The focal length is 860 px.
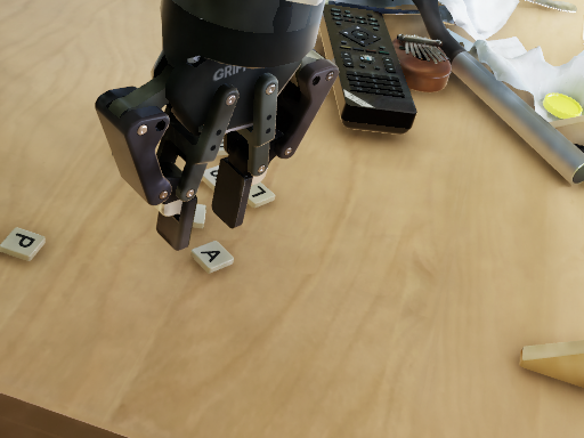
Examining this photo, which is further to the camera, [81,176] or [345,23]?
[345,23]

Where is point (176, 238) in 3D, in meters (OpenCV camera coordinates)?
(-0.062, 0.011, 0.463)

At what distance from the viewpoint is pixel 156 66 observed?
1.297 ft

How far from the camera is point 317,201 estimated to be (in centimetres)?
56.1

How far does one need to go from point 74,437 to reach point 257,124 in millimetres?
176

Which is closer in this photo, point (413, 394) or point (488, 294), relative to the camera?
point (413, 394)

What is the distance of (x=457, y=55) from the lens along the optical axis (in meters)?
0.719

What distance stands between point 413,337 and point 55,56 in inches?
13.38

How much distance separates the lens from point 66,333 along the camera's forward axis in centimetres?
43.5

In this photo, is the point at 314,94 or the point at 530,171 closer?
the point at 314,94

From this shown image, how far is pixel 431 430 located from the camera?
43.4 centimetres

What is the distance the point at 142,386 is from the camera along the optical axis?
420 millimetres

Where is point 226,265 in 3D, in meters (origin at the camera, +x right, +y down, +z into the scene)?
(-0.038, 0.027, 0.495)

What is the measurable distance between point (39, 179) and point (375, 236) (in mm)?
211

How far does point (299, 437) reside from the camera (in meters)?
0.415

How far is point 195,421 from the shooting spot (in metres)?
0.410

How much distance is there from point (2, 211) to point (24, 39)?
0.199m
